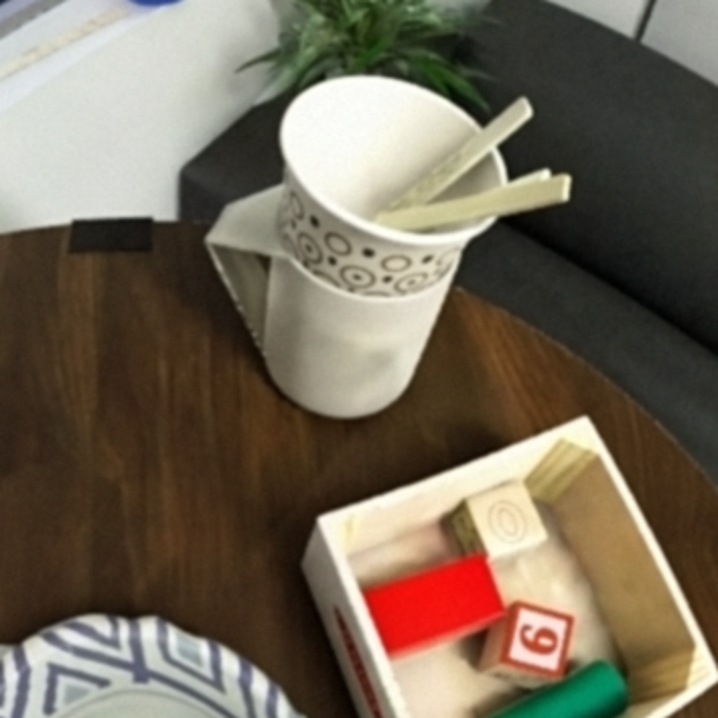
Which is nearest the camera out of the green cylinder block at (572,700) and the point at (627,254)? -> the green cylinder block at (572,700)
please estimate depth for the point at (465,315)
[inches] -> approx. 16.2 in
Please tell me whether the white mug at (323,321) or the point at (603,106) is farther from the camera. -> the point at (603,106)
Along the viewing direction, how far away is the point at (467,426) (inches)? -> approx. 14.6 in
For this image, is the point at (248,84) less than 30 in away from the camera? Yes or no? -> no
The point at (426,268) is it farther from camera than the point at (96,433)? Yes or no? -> no
